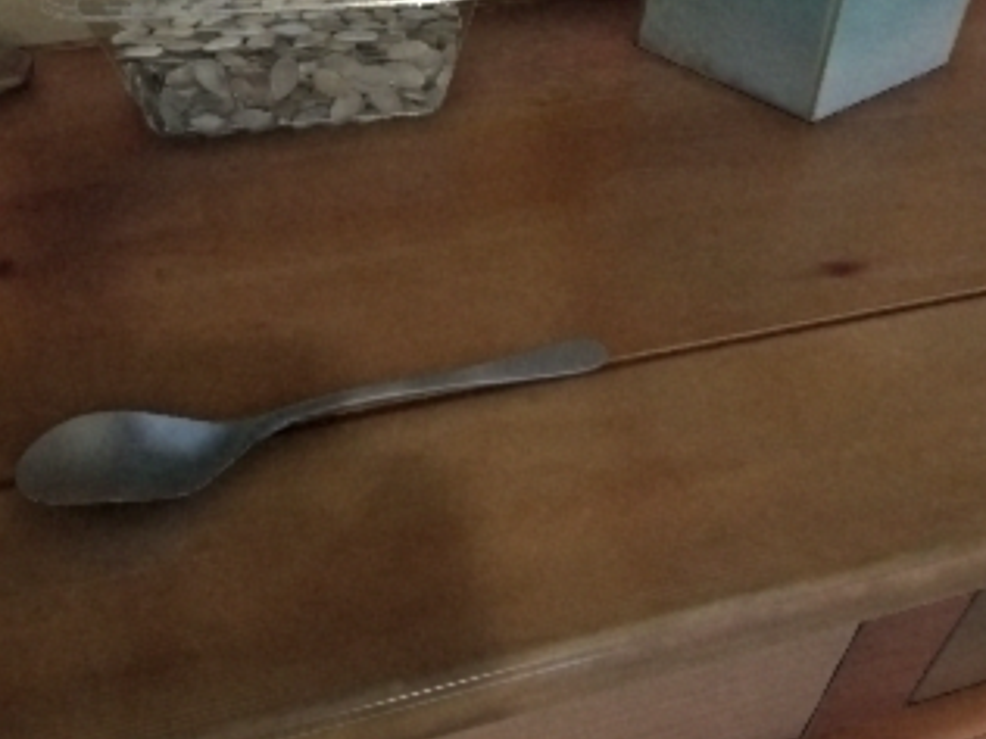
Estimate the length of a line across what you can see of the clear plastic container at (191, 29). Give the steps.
Physical span ≈ 15.6 cm
Edge pixels: (87, 25), (477, 2)
Span in pixels = √((477 − 87)² + (25 − 2)²) = 391 px
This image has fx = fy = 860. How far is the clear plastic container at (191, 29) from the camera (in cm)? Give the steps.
Depth = focal length × physical span / span in pixels = 860 × 15.6 / 391 = 34.3 cm
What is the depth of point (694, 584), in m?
0.208
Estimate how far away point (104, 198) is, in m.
0.347
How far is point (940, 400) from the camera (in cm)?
25.6
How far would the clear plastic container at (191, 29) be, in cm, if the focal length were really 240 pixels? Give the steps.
Depth = focal length × physical span / span in pixels = 240 × 15.6 / 391 = 9.6 cm
